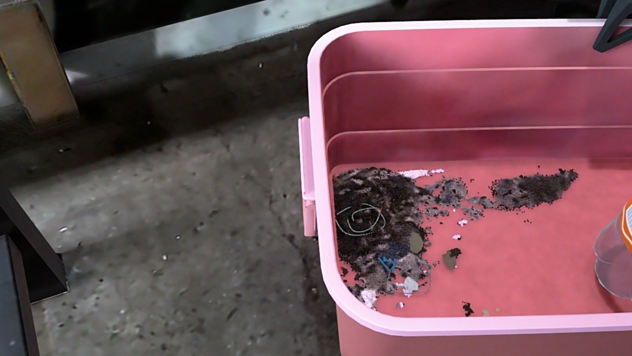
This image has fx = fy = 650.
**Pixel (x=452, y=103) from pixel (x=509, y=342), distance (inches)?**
12.6 inches

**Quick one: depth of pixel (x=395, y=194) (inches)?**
31.0 inches

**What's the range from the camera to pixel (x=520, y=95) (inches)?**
29.7 inches

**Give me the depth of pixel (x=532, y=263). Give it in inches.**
29.5 inches

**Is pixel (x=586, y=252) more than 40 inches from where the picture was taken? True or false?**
false

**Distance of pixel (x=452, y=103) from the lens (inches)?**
29.8 inches

